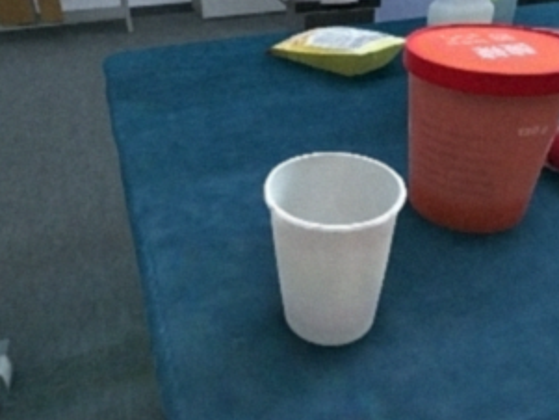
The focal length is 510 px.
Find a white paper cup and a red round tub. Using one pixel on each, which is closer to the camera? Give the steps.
White paper cup: pixel (335, 300), depth ≈ 25.5 cm
Red round tub: pixel (461, 181), depth ≈ 34.1 cm
Comparison: 25.5 < 34.1
Closer to the camera: white paper cup
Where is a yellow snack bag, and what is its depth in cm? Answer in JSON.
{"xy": [344, 52], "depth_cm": 61.2}
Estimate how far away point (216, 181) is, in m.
0.428
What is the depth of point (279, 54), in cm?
71.1
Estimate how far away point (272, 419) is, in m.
0.239
